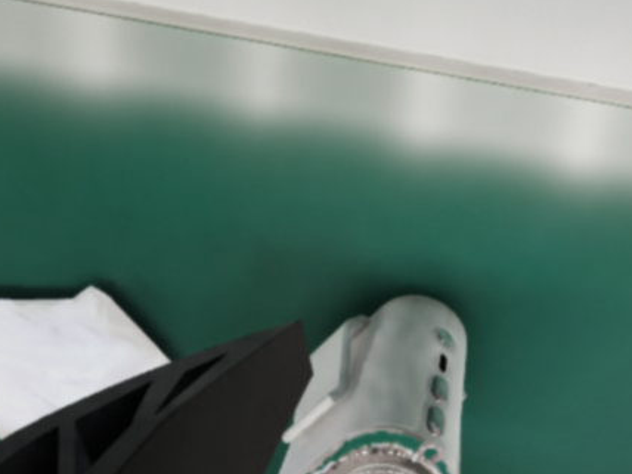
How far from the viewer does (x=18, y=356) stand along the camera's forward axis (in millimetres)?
294

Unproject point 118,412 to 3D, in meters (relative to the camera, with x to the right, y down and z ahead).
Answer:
(-0.025, 0.025, 0.102)

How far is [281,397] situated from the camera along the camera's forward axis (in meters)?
0.12

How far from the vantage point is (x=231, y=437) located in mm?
103

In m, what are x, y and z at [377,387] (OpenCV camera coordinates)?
(0.021, 0.046, 0.206)

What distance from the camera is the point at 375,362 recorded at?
21.9 cm

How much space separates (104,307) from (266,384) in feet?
0.58

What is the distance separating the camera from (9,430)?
0.32m

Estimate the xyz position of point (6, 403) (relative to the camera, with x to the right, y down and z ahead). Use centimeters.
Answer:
(-11.6, 6.9, 30.8)

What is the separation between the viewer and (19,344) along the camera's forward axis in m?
0.29

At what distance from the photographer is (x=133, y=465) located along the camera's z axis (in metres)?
0.08

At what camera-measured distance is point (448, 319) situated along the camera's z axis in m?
0.24

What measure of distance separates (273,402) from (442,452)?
85mm

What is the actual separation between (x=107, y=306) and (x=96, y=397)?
0.18 m

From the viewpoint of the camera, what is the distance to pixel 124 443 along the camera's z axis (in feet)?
0.29
